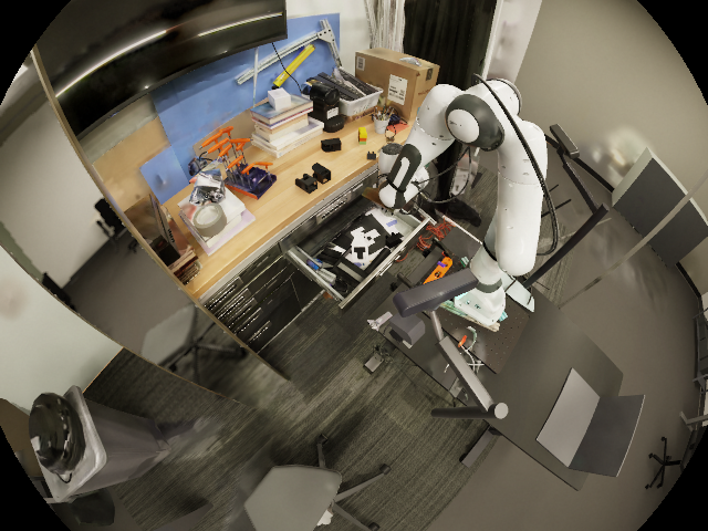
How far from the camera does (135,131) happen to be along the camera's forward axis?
839 mm

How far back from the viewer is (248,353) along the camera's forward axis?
1.04m

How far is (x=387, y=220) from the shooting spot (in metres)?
1.22

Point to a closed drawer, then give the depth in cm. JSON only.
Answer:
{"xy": [230, 288], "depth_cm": 89.7}

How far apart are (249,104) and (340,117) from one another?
527 millimetres

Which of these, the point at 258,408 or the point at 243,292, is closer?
the point at 243,292

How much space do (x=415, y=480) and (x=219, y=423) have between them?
4.017 feet

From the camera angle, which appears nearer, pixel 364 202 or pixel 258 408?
pixel 364 202

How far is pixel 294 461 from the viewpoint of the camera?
48.26 inches

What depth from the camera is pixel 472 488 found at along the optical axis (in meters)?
1.14

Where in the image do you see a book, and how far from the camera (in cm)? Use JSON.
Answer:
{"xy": [299, 106], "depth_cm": 101.1}

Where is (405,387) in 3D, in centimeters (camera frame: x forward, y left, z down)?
(148.9, -31.2, 74.2)

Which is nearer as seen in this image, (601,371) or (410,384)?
(601,371)

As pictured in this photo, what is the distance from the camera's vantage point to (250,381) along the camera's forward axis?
1160 mm

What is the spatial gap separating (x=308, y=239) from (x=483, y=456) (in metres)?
1.66

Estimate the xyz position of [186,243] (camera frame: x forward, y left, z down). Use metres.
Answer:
(0.753, 0.546, -0.070)

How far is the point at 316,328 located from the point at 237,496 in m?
1.23

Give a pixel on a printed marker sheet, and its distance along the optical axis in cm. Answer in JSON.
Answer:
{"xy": [373, 231], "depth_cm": 118.4}

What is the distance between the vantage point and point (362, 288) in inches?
38.00

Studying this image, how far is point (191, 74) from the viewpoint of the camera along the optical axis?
0.84 m

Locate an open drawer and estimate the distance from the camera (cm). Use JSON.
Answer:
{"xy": [410, 228], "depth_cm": 121.0}
